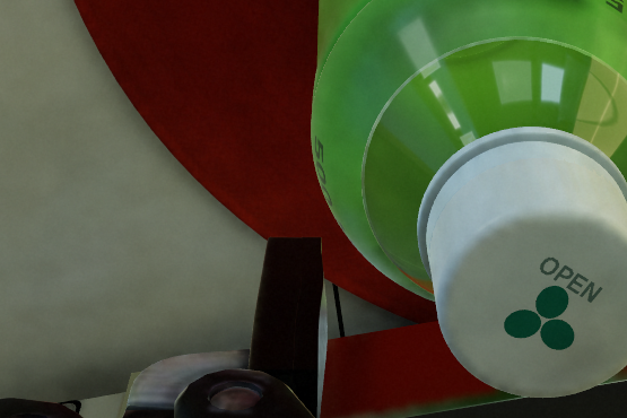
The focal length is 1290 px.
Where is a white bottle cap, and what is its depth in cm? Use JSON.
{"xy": [542, 241], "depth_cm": 16.9}
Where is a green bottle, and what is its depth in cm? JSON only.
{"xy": [424, 93], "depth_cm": 20.0}
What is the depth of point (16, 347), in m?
0.414
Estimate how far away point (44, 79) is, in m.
0.386
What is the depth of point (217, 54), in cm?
38.0
